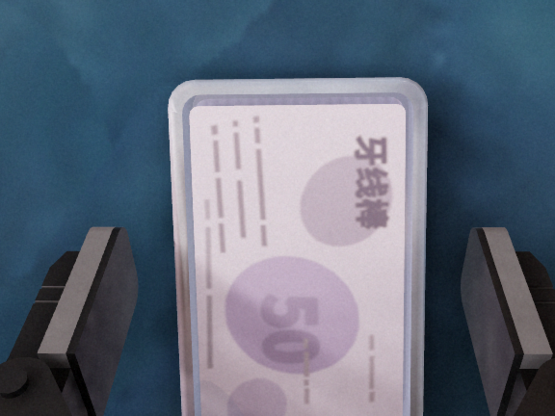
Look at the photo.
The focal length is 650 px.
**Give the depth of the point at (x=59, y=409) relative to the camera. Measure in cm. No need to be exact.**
11 centimetres.

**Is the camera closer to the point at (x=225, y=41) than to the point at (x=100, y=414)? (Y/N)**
N.

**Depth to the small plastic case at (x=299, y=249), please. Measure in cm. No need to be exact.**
15 centimetres.

